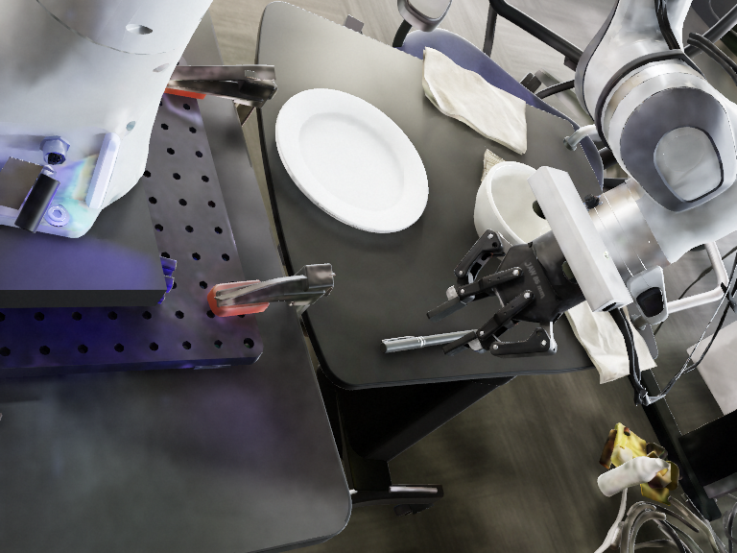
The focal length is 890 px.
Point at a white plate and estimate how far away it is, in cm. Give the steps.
Position in the image: (350, 181)
Edge pixels: (289, 98), (413, 222)
Span in the image = √((413 - 289)² + (222 - 98)²) = 175 px
Real span ≈ 19.2 cm
Distance from the camera = focal length · real span / span in the image = 890 · 19.2 / 175 = 97.6 cm
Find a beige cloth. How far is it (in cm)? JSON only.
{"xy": [503, 116], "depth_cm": 120.2}
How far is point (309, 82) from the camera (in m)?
1.032
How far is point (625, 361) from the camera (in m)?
1.036
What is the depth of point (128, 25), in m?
0.499
